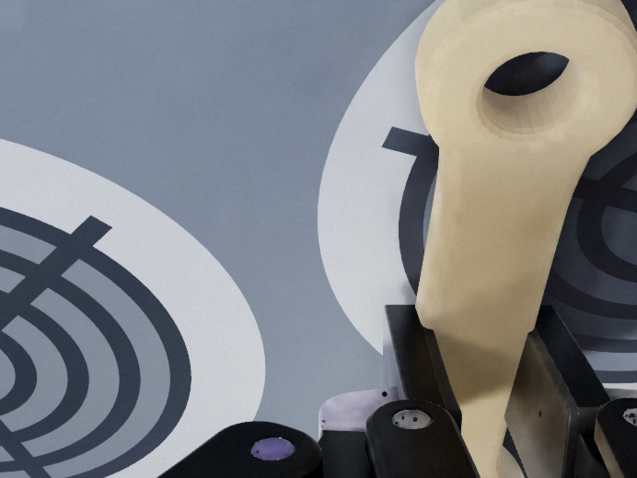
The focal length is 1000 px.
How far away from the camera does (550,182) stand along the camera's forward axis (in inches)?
5.30

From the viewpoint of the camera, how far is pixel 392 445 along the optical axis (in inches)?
4.62

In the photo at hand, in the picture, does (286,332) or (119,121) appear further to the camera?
(286,332)

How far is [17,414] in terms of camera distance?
195 mm

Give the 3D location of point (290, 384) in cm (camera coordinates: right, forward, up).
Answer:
(-0.5, 19.0, -2.8)

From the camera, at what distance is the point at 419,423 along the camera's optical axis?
4.82 inches

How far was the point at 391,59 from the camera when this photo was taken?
0.14 m

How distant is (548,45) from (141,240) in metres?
0.07

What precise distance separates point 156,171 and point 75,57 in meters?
0.02

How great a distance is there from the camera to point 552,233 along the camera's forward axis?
142 millimetres

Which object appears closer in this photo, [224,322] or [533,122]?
[533,122]

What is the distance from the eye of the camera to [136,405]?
194 mm

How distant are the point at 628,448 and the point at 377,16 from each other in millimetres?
63

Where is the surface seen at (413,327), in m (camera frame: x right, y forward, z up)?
(0.015, 0.157, -0.014)

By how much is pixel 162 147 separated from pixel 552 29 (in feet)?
0.20

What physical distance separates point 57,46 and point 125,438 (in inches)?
3.73

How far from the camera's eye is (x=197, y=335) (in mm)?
179

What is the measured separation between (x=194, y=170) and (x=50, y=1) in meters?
0.03

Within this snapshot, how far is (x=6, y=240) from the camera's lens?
16.0 cm

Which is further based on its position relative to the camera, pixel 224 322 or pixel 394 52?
pixel 224 322

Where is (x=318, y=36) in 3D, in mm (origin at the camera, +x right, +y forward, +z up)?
(0, 134, 27)
